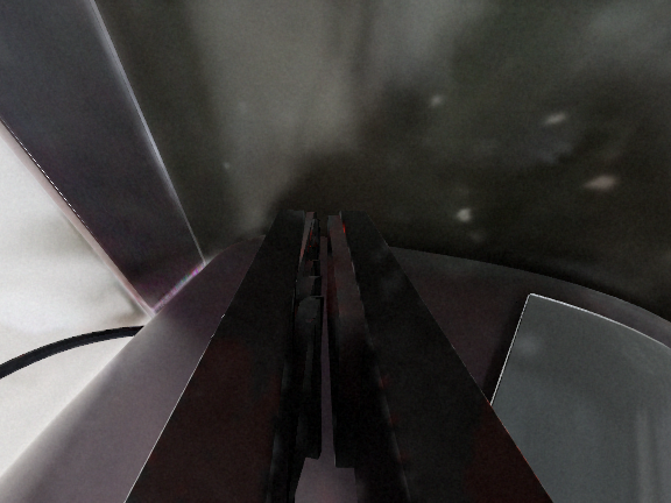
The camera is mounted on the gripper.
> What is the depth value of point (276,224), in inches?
2.7 inches
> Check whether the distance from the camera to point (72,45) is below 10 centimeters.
nope
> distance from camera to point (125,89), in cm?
18.4 centimeters
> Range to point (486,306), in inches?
4.6 inches
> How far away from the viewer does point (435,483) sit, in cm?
2.0 centimeters
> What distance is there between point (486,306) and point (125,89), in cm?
22.5 centimeters
